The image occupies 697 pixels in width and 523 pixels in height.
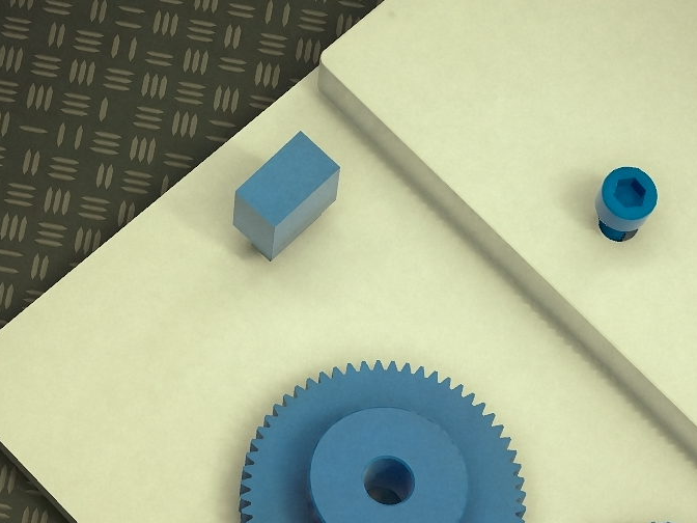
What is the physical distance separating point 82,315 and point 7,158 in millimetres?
47

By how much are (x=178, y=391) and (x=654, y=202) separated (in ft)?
0.37

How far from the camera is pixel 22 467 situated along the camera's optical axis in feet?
1.89

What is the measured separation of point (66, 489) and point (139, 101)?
3.92 inches

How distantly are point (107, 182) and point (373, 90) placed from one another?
2.60 inches

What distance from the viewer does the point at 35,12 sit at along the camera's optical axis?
62.6 cm

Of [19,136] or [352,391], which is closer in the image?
[352,391]

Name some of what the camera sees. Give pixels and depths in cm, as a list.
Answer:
- small blue cylinder (628, 192): 58.4 cm
- blue block (312, 189): 57.6 cm

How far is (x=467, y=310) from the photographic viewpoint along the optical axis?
59.6 cm

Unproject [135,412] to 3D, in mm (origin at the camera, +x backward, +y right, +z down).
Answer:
(-581, -47, 34)

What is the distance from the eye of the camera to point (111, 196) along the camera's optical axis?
0.61 m

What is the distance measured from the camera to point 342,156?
1.997ft

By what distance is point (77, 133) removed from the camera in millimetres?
614

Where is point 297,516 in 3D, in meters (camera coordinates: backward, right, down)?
(-0.564, -0.011, 0.055)

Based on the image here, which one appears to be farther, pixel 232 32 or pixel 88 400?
pixel 232 32

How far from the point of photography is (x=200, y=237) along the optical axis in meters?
0.60

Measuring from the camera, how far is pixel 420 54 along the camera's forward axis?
0.60m
